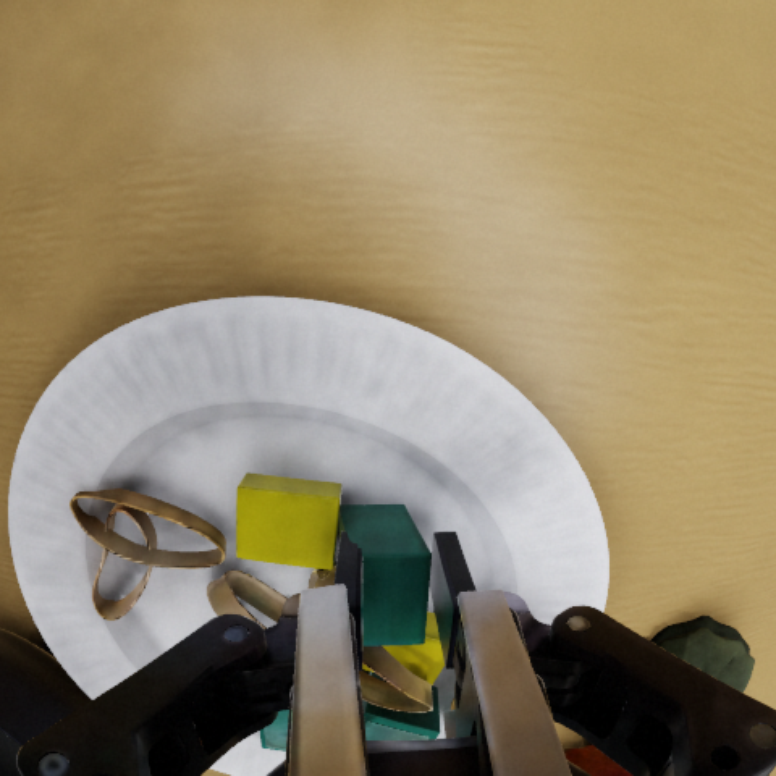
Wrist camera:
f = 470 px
How far must the jaws travel forward to reach the level of the yellow block seen at (298, 539)?
=> The yellow block seen at (298, 539) is 0.5 cm ahead.
Find the gripper displacement, left-right and up-down in the camera view, that aligns it with the yellow block seen at (298, 539).
=> Translate 3.1 cm to the left and 0.4 cm up.
